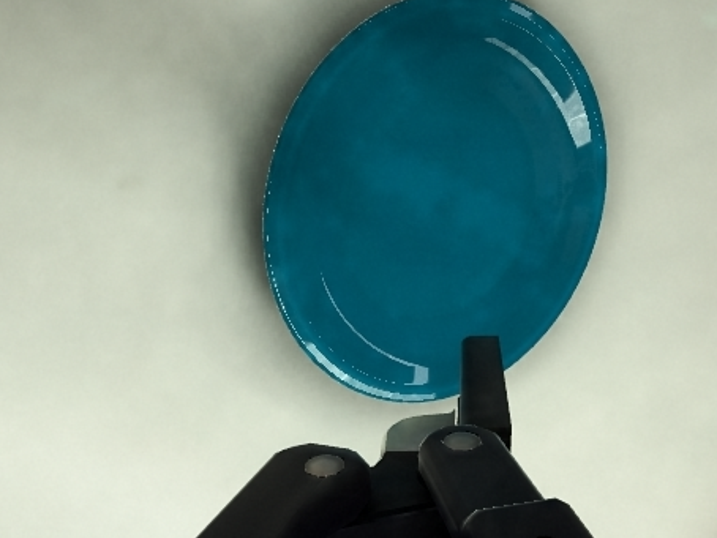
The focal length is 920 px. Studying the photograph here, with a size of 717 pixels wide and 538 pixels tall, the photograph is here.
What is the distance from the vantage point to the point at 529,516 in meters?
0.097

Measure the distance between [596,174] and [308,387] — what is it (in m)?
0.093

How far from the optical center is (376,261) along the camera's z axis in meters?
0.220

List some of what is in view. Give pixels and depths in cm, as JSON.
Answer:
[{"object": "teal plate", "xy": [455, 90], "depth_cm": 21.9}]

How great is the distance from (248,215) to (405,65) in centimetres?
4.8

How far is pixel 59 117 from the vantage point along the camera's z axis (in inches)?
7.46

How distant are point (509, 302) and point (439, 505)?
5.34 inches

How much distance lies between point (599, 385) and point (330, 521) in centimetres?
17.9

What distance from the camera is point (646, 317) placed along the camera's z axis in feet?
0.899

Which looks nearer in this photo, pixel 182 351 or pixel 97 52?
pixel 97 52

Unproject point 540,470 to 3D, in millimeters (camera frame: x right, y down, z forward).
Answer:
(55, 61, 271)

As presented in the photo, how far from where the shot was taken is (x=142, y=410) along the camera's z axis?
212mm

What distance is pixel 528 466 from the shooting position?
26.8 cm

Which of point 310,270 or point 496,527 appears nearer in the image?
point 496,527

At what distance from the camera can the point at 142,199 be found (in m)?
0.200

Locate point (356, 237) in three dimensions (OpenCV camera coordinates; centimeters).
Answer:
(0.0, -0.7, 21.6)

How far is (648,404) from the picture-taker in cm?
28.4
